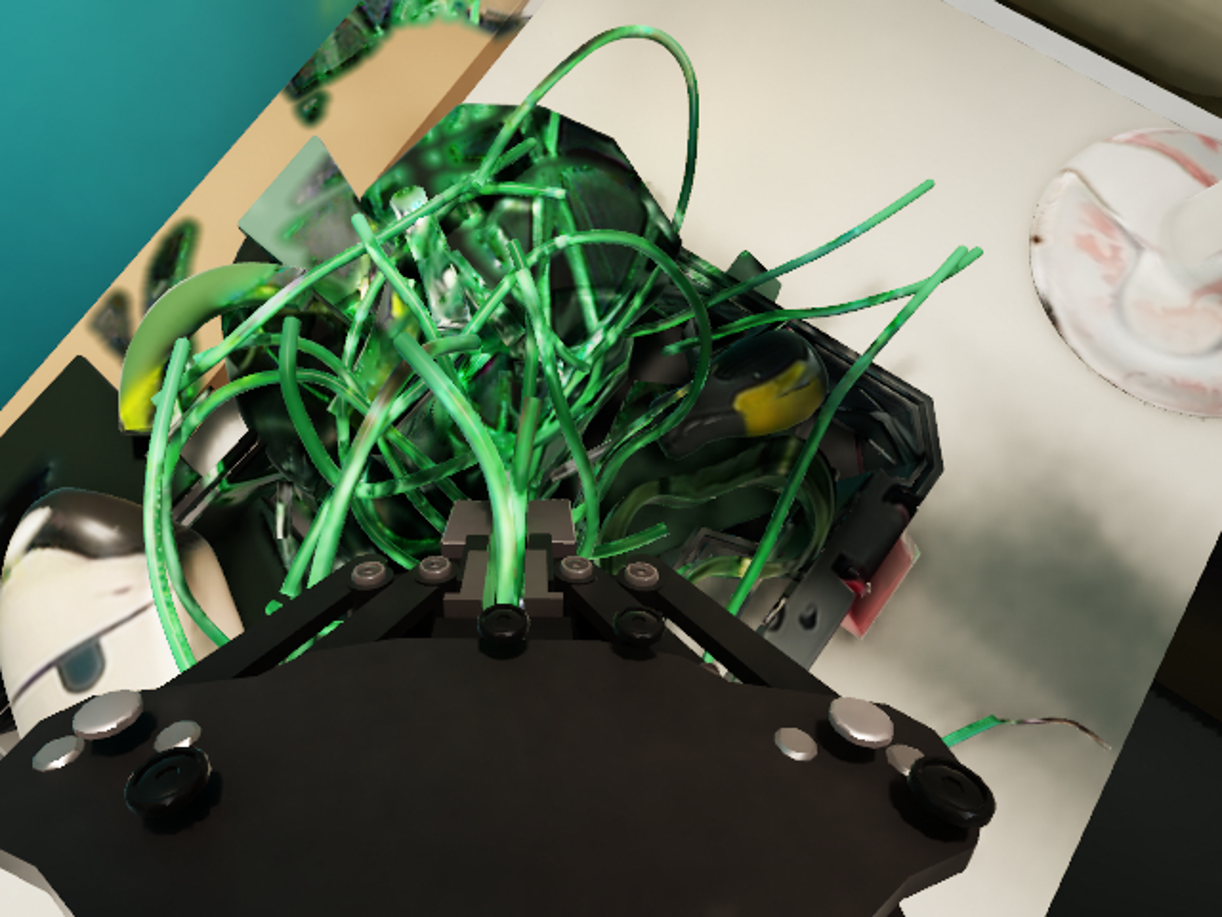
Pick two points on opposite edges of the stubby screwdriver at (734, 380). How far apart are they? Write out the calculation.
Actual size ~ 3.1 cm
Opposite edges: (726, 349), (750, 435)
Apparent size = sqrt((750 - 726)**2 + (435 - 349)**2) = 89 px
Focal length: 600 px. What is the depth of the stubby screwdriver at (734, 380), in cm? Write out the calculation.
Distance from the camera = focal length * actual size / apparent size = 600 * 3.1 / 89 = 20.9 cm
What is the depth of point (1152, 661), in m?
0.239
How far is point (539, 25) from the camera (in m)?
0.293
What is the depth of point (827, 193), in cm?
27.7
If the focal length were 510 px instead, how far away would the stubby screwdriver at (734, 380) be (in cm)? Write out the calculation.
Distance from the camera = focal length * actual size / apparent size = 510 * 3.1 / 89 = 17.8 cm
